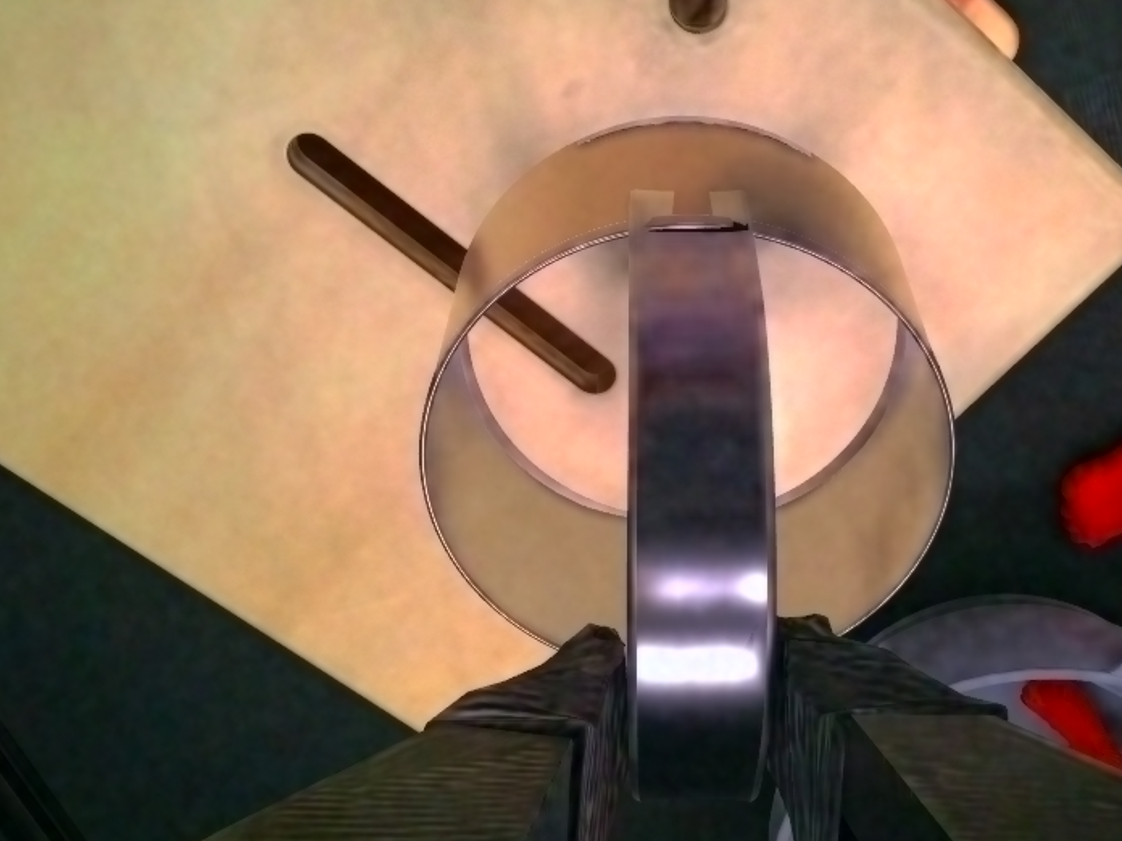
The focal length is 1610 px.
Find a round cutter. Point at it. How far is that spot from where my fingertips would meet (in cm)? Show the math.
Where the fingertips would meet: at (695, 644), depth ≈ 15.0 cm
Round cutter: at (697, 680), depth ≈ 13.2 cm
Ahead = object depth − fingertip depth = 13.2 − 15.0 = -1.8 cm
Right of the fingertips ≈ 0.0 cm
Down from the fingertips ≈ 0.2 cm
Straight-line distance = √(ahead² + right² + down²) = √((-1.8)² + 0.0² + 0.2²) = 1.8 cm
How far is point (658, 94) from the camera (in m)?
0.226
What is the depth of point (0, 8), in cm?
21.8
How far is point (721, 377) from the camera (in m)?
0.137
